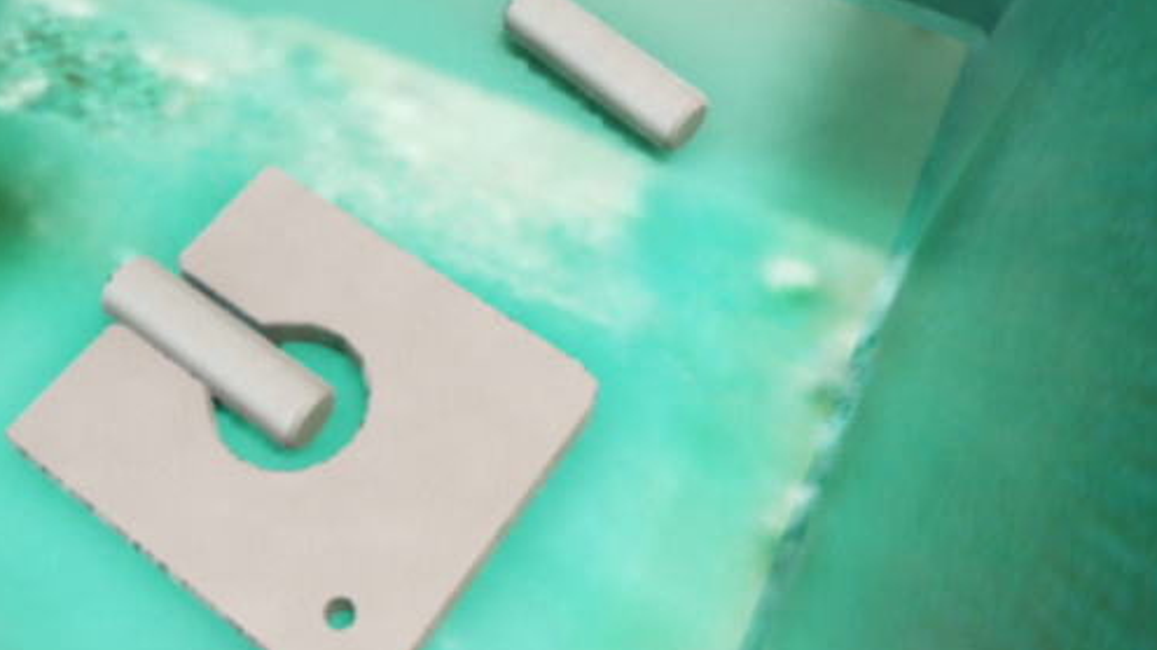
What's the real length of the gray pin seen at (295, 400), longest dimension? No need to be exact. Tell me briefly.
0.03 metres end to end.
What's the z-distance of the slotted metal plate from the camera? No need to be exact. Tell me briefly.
I'd say 0.15 metres.
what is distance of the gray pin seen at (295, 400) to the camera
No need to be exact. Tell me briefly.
About 0.15 metres.
